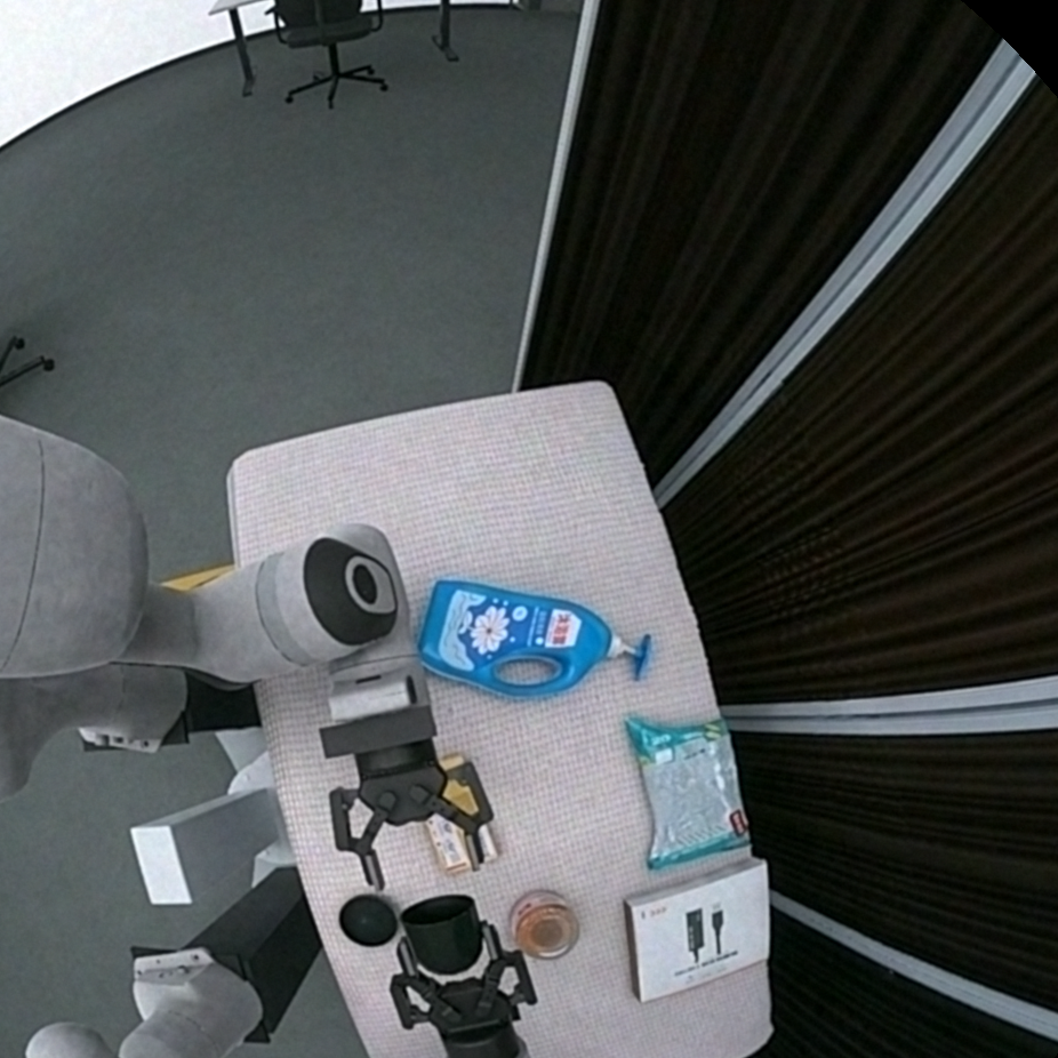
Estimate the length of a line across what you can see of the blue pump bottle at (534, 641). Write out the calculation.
Physical size ~ 13.1 cm
Edges: (524, 697), (543, 596)
Size in pixels = sqrt((543 - 524)**2 + (697 - 596)**2) = 103 px
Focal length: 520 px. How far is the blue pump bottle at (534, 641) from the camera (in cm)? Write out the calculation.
Distance = focal length * physical size / size in pixels = 520 * 13.1 / 103 = 66.1 cm
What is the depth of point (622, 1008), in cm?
56.7
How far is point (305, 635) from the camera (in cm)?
35.6
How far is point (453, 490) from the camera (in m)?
0.748
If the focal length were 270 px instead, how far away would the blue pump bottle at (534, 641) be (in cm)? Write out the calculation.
Distance = focal length * physical size / size in pixels = 270 * 13.1 / 103 = 34.3 cm
